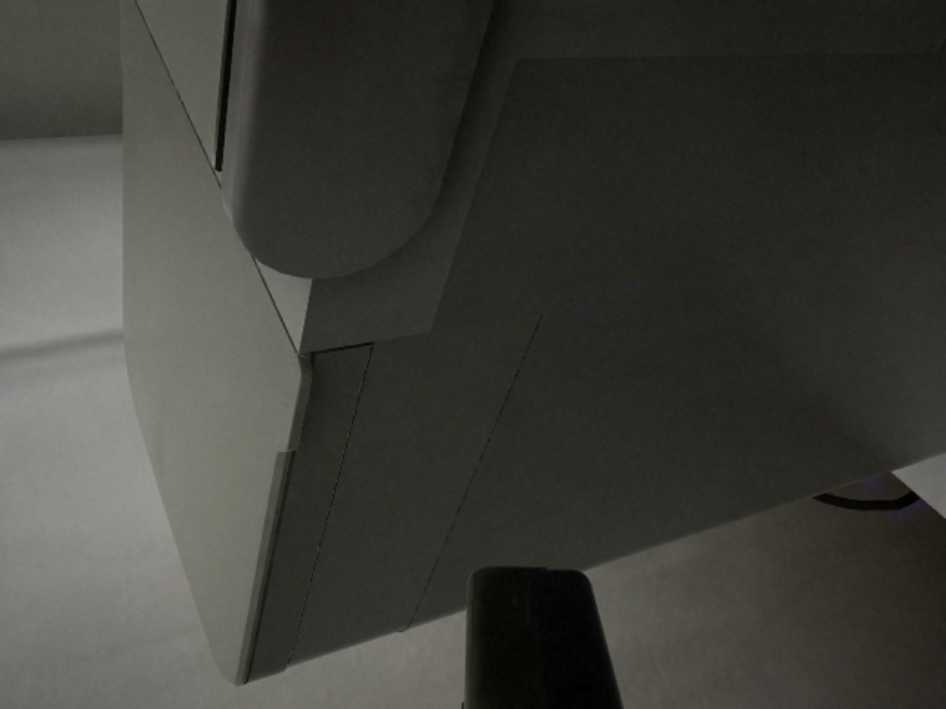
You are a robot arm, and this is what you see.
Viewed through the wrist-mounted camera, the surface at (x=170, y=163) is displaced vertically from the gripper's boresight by 0.045 metres up.
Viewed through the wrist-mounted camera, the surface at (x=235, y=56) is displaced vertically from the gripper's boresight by 0.059 metres up.
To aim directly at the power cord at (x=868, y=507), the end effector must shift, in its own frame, down.
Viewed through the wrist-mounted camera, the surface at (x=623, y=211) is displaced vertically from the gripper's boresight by 0.039 metres up.
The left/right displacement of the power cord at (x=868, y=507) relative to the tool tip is 0.200 metres right.
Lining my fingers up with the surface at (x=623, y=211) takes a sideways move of 0.017 metres right.
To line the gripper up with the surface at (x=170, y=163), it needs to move 0.063 metres left.
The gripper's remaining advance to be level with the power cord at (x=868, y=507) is 0.375 metres.
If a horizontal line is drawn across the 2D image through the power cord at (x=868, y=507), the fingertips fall below it.
